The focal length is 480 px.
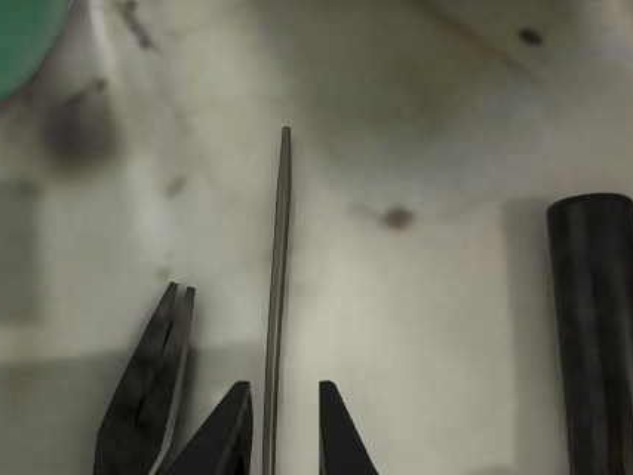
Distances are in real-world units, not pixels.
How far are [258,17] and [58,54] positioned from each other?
6.9 centimetres

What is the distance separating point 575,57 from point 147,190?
147mm

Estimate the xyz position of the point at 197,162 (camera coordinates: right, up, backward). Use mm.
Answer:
(-38, 24, -155)

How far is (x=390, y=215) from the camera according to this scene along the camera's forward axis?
5.92 inches

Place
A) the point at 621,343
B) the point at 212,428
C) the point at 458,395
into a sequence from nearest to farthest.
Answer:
the point at 212,428, the point at 621,343, the point at 458,395

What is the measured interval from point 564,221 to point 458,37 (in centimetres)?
7.3

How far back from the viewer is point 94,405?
0.460 feet

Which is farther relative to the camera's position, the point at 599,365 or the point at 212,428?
the point at 599,365

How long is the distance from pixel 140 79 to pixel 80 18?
0.106 ft

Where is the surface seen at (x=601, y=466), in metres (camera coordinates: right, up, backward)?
(0.068, -0.055, -0.115)

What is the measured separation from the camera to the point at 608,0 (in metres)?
0.164

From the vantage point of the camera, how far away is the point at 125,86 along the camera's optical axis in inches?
6.35

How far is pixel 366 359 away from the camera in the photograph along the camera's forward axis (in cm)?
14.2

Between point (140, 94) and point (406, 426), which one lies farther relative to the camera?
point (140, 94)

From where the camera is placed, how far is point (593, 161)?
15.3cm

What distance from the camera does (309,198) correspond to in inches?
5.99

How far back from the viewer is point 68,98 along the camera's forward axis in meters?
0.161
